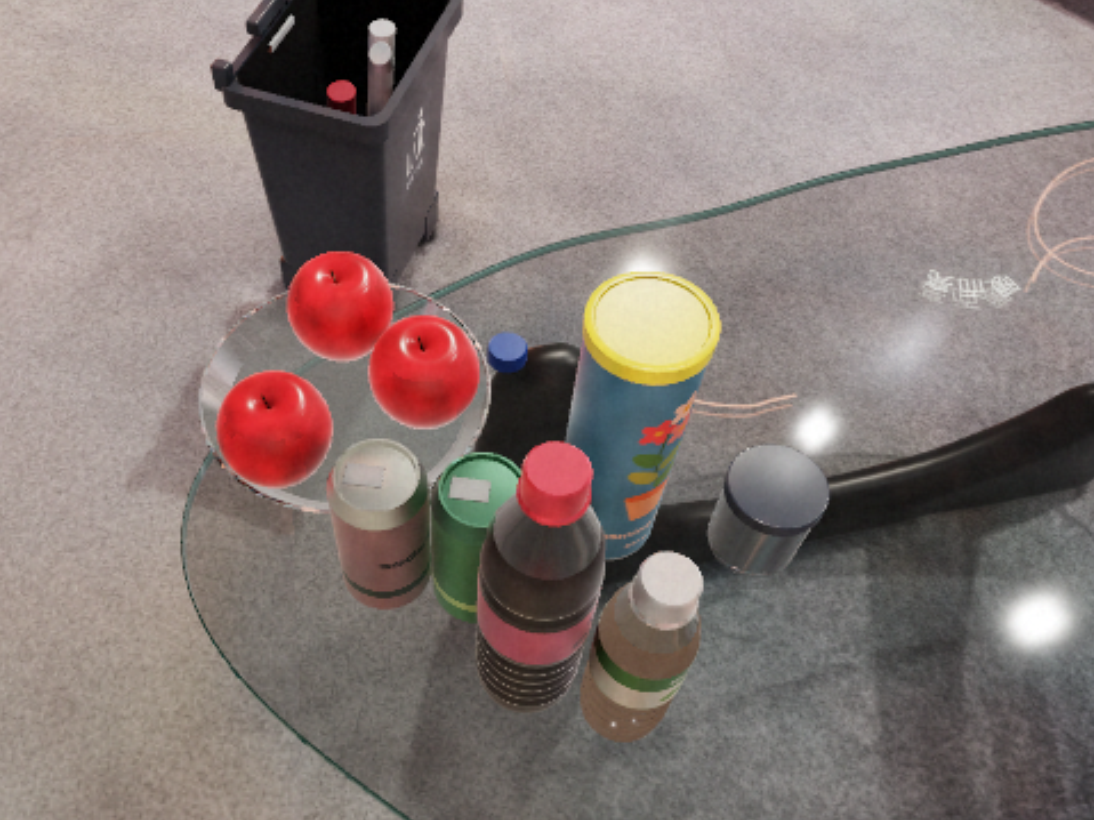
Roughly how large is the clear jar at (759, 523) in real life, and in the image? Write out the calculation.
Real size ≈ 8.8 cm
Endpoints: (734, 573), (796, 450)
Size in the image = √((796 - 734)² + (573 - 450)²) = 138 px
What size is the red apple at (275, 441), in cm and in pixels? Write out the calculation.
Real size ≈ 7.7 cm
Endpoints: (275, 370), (275, 488)
Size in the image = 488 - 370 = 118 px
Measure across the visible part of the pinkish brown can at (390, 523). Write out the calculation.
Real size ≈ 5.4 cm
Endpoints: (333, 525), (429, 522)
Size in the image = √((429 - 333)² + (525 - 522)²) = 96 px
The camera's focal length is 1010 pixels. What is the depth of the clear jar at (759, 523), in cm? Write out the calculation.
Depth = focal length · real size / size in the image = 1010 · 8.8 / 138 = 64.4 cm
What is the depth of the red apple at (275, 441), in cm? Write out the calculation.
Depth = focal length · real size / size in the image = 1010 · 7.7 / 118 = 65.9 cm
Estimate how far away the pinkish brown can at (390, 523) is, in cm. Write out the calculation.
Depth = focal length · real size / size in the image = 1010 · 5.4 / 96 = 56.8 cm
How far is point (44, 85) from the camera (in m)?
1.57
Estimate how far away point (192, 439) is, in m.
1.19
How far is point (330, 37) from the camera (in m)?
1.21
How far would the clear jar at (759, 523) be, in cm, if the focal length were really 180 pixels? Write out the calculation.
Depth = focal length · real size / size in the image = 180 · 8.8 / 138 = 11.5 cm
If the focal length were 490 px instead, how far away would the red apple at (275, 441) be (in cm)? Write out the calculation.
Depth = focal length · real size / size in the image = 490 · 7.7 / 118 = 32.0 cm
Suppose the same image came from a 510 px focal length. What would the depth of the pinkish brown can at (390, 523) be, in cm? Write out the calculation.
Depth = focal length · real size / size in the image = 510 · 5.4 / 96 = 28.7 cm
